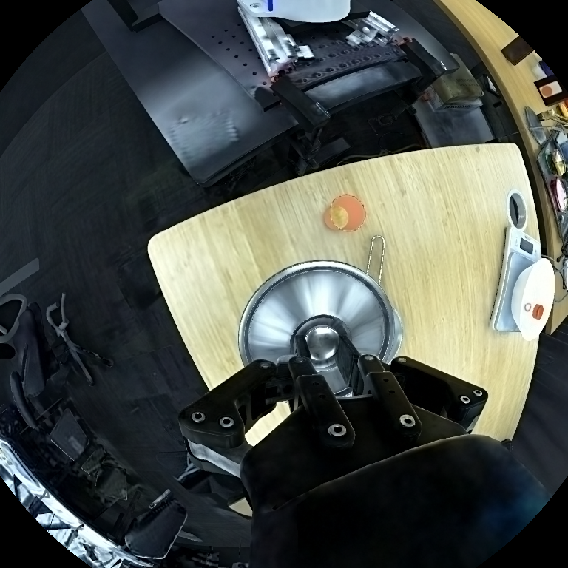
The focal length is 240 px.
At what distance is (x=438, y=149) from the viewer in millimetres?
275

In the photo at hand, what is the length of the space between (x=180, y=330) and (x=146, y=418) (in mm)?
1397

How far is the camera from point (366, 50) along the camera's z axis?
235mm

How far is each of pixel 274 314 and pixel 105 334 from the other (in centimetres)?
139.7

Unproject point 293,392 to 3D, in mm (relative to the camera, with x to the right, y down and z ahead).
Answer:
(5, 56, 114)

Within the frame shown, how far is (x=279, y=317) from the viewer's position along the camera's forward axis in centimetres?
16.3

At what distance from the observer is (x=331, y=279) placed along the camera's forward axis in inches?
6.41

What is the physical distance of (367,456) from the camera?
56 mm

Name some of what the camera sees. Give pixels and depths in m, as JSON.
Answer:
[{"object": "office chair", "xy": [162, 518], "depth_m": 0.677}, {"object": "white bowl", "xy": [533, 285], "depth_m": 0.289}]

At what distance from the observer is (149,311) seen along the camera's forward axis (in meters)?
1.057

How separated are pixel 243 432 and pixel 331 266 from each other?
0.118 metres

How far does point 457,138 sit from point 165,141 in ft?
5.071

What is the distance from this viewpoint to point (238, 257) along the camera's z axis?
0.296 m

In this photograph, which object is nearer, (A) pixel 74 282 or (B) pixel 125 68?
(B) pixel 125 68

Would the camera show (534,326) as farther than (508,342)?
No

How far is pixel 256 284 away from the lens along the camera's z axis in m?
0.303

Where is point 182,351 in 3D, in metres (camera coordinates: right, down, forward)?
(-0.520, 0.346, 1.097)

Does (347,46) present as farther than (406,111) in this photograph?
No
